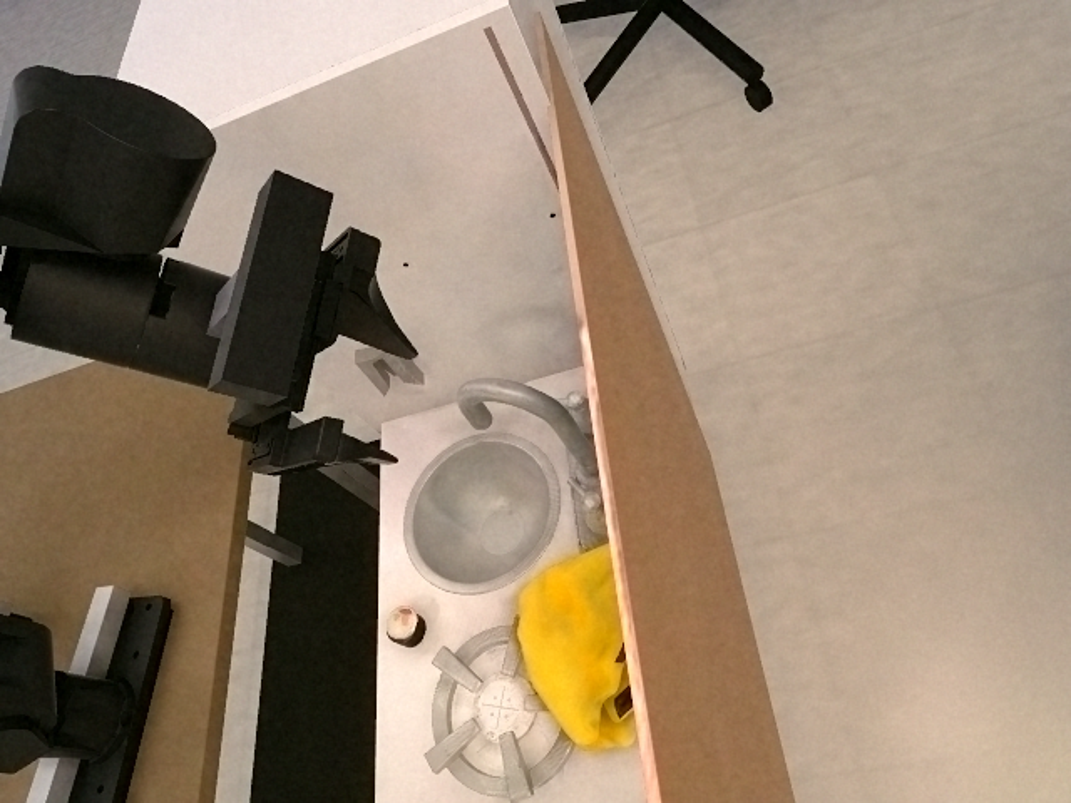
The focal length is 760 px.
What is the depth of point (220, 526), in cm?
69.1
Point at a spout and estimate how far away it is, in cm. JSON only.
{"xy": [561, 424], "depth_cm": 58.7}
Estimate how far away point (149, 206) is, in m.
0.30
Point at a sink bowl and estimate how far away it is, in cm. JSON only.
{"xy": [514, 485], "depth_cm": 77.1}
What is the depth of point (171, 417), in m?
0.79
